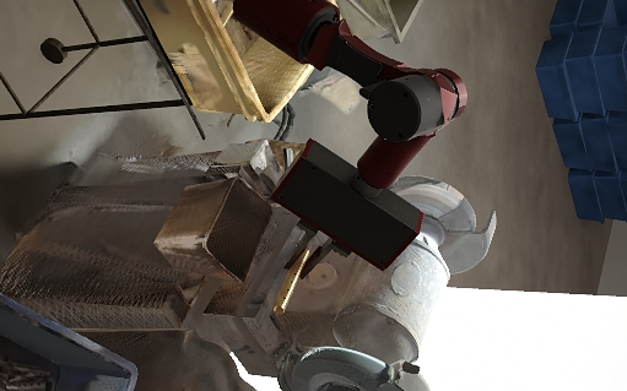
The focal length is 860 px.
Query: Distance, the rusty open-top container at (227, 221) to the pale yellow-tan tube at (280, 300)? No need to be exact.
Result: approximately 0.7 metres
Query: For this image, determine the depth of the spot at pixel (230, 52). No need to be exact.
Result: approximately 1.4 metres
Query: Based on this photo, what's the distance between the blue bin at (87, 374) and the spot at pixel (162, 5)? No need to be exact.
Result: approximately 0.6 metres
Query: I want to know how far the spot at pixel (378, 212) is from the spot at pixel (200, 221). No need to be exact.
Result: approximately 0.7 metres
Query: Camera-to-rusty open-top container at (227, 221) range? No need to be exact.
Result: approximately 1.7 metres
Query: Is the spot at pixel (426, 239) in excess of 1.2 metres from the lens?
Result: yes
Query: Compute the depth of the spot at pixel (162, 5) in camera coordinates. No need to be exact.
Result: approximately 1.4 metres
